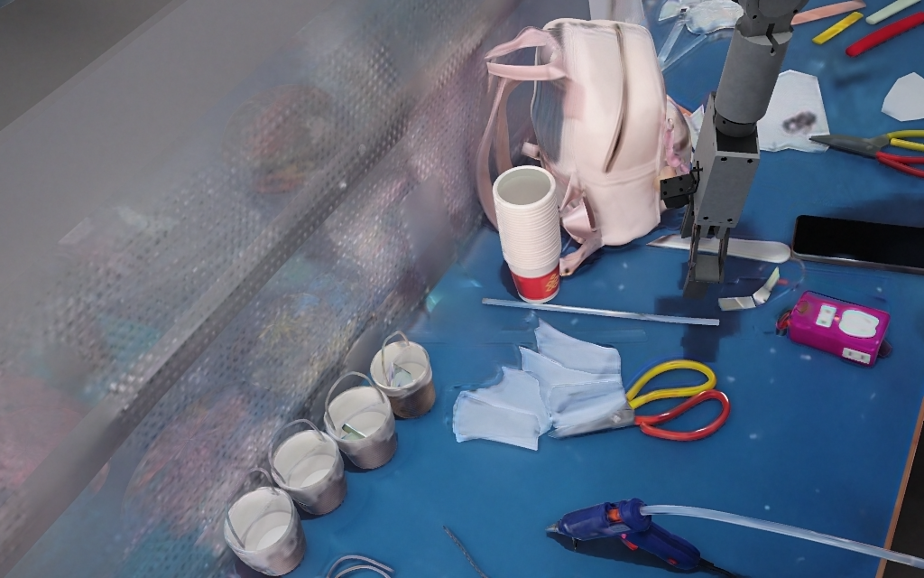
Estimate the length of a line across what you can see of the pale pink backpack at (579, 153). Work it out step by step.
True span ≈ 30.3 cm
Endpoints: (527, 26), (617, 245)
Span in the image = sqrt((617 - 527)^2 + (245 - 26)^2) = 237 px
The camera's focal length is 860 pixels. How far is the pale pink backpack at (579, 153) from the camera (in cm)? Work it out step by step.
Depth = focal length * true span / span in the image = 860 * 30.3 / 237 = 109.9 cm
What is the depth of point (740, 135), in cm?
78.6
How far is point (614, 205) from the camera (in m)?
1.087
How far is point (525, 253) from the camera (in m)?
1.023
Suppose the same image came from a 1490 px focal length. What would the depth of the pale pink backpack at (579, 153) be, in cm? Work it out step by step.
Depth = focal length * true span / span in the image = 1490 * 30.3 / 237 = 190.5 cm
